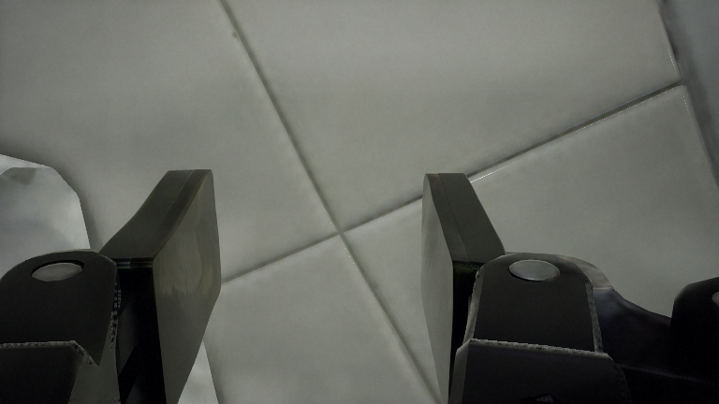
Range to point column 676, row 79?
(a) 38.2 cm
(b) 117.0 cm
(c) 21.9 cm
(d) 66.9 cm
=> (c) 21.9 cm
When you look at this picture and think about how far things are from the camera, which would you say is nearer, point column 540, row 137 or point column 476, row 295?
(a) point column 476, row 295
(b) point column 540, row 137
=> (a) point column 476, row 295
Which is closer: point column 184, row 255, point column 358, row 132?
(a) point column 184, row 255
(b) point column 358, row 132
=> (a) point column 184, row 255
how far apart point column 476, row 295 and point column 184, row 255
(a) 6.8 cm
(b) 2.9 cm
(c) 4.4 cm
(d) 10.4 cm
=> (c) 4.4 cm
